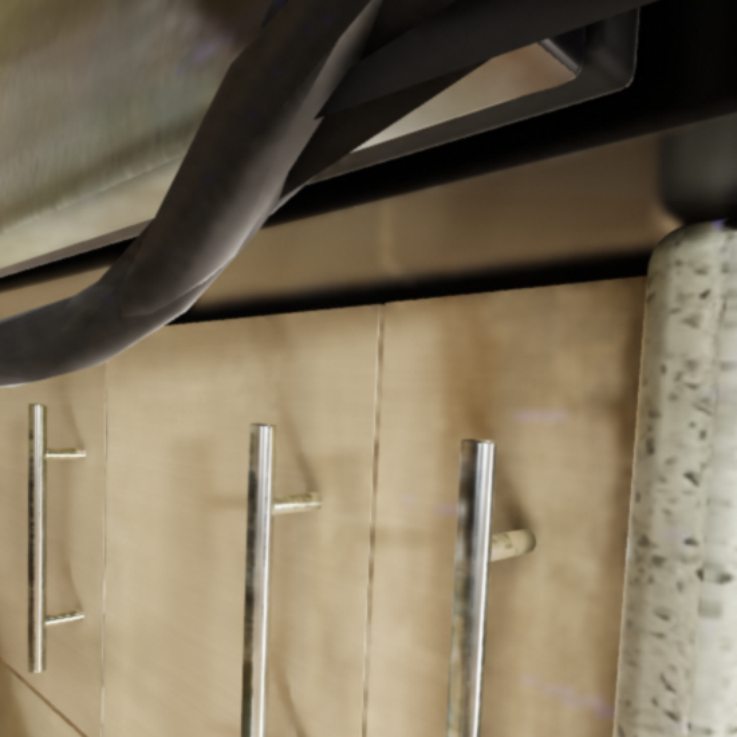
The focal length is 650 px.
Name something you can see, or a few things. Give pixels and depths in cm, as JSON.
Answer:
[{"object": "drawer", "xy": [52, 472], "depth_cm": 58.5}]

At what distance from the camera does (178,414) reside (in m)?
0.425

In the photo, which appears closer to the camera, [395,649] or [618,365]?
[618,365]

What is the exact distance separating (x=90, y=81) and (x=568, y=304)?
0.505 feet

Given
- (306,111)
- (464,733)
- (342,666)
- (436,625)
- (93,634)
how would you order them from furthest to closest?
(93,634)
(342,666)
(436,625)
(464,733)
(306,111)

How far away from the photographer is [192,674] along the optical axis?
39.7 cm

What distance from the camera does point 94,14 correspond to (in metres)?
0.201

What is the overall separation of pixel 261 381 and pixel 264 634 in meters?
0.132

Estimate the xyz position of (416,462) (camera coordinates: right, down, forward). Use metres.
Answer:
(0.021, 0.041, 0.271)

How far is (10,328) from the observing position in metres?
0.073

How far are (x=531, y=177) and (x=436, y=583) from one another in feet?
0.550

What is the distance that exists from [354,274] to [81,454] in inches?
13.68

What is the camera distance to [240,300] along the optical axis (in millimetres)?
380

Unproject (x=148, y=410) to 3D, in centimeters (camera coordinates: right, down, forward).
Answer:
(-14.2, 3.2, 45.7)

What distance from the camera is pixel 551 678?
21.2cm

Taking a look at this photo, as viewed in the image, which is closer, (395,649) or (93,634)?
(395,649)

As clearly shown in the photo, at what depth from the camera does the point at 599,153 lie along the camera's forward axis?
13.5 cm

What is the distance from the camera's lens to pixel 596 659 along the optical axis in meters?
0.200
